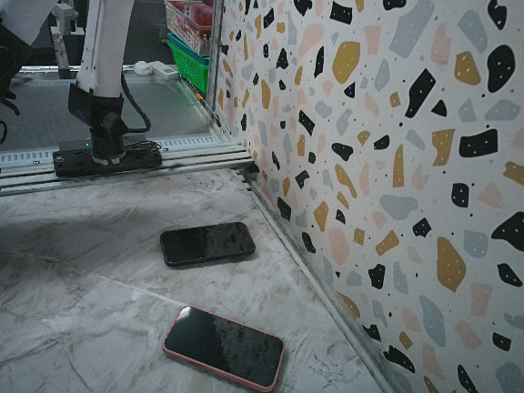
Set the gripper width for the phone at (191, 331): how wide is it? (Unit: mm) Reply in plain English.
It measures about 67 mm.
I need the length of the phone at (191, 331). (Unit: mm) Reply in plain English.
It's 146 mm long.
